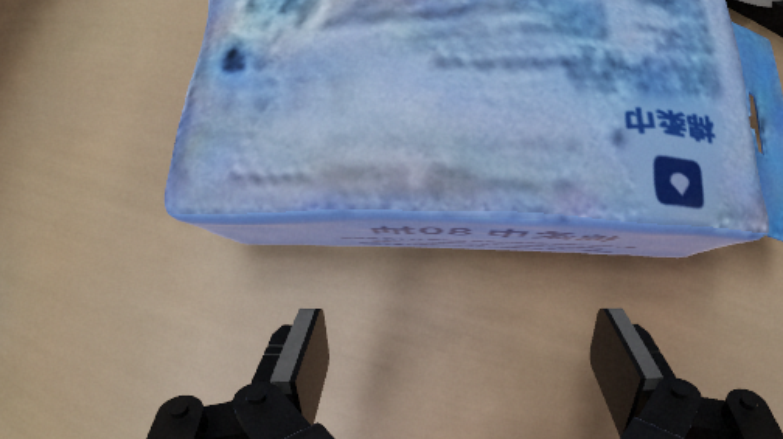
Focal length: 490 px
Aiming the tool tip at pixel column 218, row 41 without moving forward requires 88 millimeters left and 91 millimeters up.
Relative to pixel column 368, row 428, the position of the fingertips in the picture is higher.
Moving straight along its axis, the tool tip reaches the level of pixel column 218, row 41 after 48 millimeters.
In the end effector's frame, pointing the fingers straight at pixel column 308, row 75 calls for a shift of 51 millimeters left and 75 millimeters up.
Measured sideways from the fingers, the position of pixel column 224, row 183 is 77 millimeters left.
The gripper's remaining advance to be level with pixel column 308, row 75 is 36 millimeters.
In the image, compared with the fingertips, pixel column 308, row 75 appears higher.
